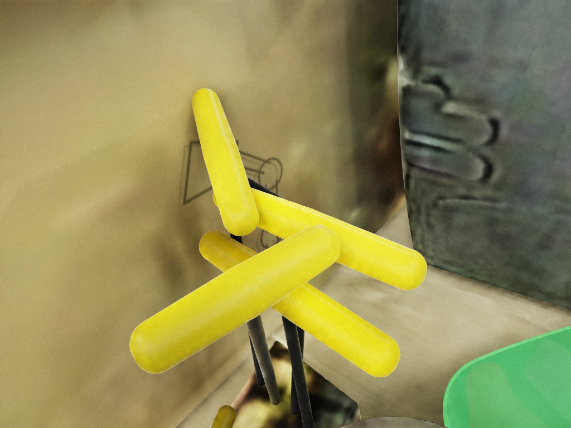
When pixel 94,69 and pixel 424,159 are compared by distance to the camera, the closer is pixel 94,69.
Of the pair pixel 292,141 and pixel 170,247, the one farther out is pixel 292,141.
The 3D distance between pixel 424,159 and pixel 292,141 comes to 121mm.
